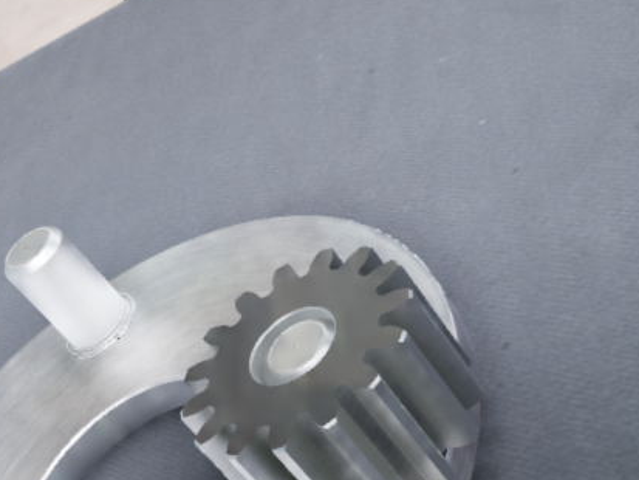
<question>So which is further, the surface at (209, 476) or the silver planetary gear seen at (331, 460)? Answer in a sentence.</question>
<answer>Depth comparison of the surface at (209, 476) and the silver planetary gear seen at (331, 460): the farther is the surface at (209, 476).</answer>
<question>Find the distance between the surface at (42, 308) and the camera. Answer in a sentence.</question>
<answer>The surface at (42, 308) has a depth from the camera of 292 millimeters.</answer>
<question>If I'm looking through this camera, how far away is the surface at (232, 474)? Answer in a sentence.</question>
<answer>The camera sees the surface at (232, 474) at a depth of 216 millimeters.</answer>
<question>Let me check the distance from the surface at (209, 476) to the silver planetary gear seen at (331, 460). Answer in a sentence.</question>
<answer>Between the surface at (209, 476) and the silver planetary gear seen at (331, 460), the distance is 58 millimeters.</answer>
<question>Figure out whether the surface at (579, 293) or the surface at (523, 10) is nearer the camera. Answer in a sentence.</question>
<answer>Checking the surface at (523, 10) against the surface at (579, 293), the one with less depth is the surface at (579, 293).</answer>
<question>If you stretched a string from the surface at (523, 10) straight to the surface at (232, 474), how long would it be? Answer in a sentence.</question>
<answer>The segment joining the surface at (523, 10) and the surface at (232, 474) has a length of 149 millimeters.</answer>
